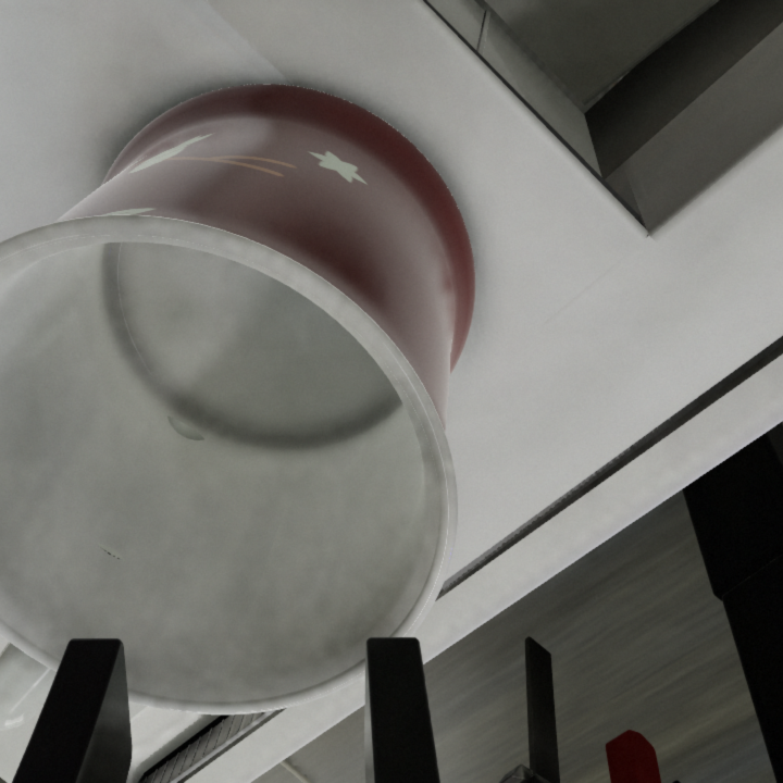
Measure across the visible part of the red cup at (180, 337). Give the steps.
Physical span ≈ 12.3 cm
Opposite edges: (165, 112), (205, 714)
Span in pixels = √((205 − 165)² + (714 − 112)²) = 603 px
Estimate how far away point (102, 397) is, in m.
0.226
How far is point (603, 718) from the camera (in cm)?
155.7
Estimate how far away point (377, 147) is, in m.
0.208
